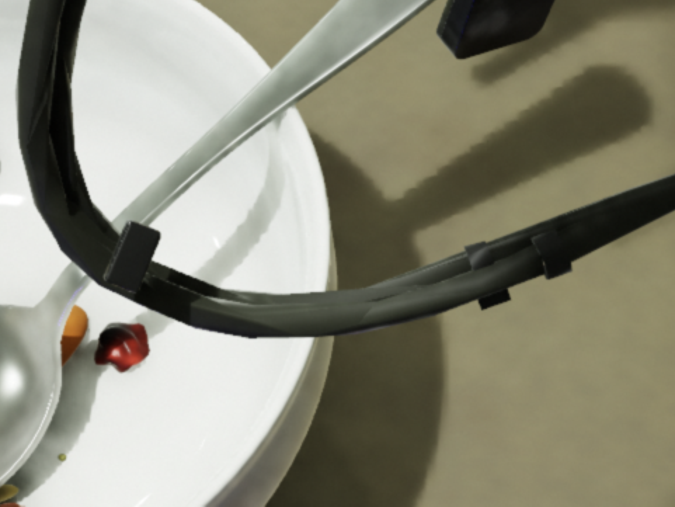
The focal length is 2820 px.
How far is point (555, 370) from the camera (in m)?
0.643
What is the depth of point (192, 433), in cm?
62.0
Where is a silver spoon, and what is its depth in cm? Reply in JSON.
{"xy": [348, 23], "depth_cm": 60.0}
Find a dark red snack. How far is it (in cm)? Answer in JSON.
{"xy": [115, 343], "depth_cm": 63.2}
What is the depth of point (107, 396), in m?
0.631
